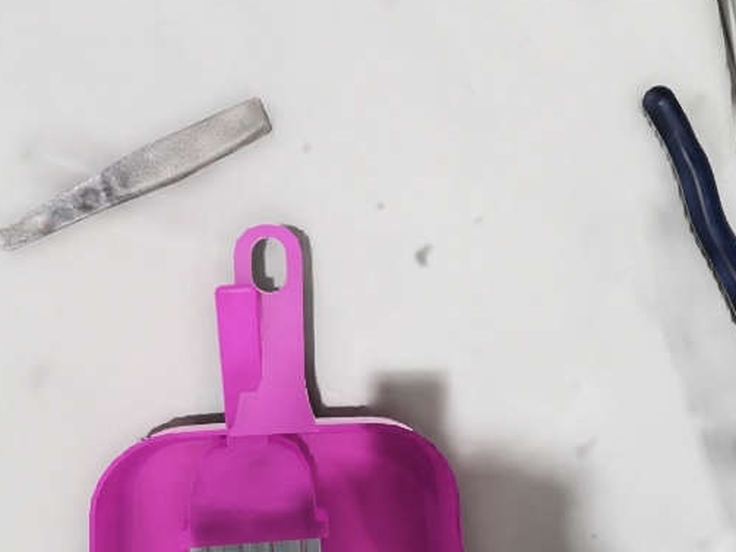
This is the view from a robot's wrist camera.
**Question:** What distance separates the surface at (161,437) from the camera? (in cm) Just the number.
**Answer:** 20.3

**Question:** What distance separates the surface at (231,350) from the camera? (in cm) Just the number.
**Answer:** 20.2

**Question:** What distance separates the small pink brush at (264,469) from the camera? (in cm) Just the number.
**Answer:** 21.2

**Question:** What distance separates the surface at (387,453) from the camera? (in cm) Just the number.
**Answer:** 23.3

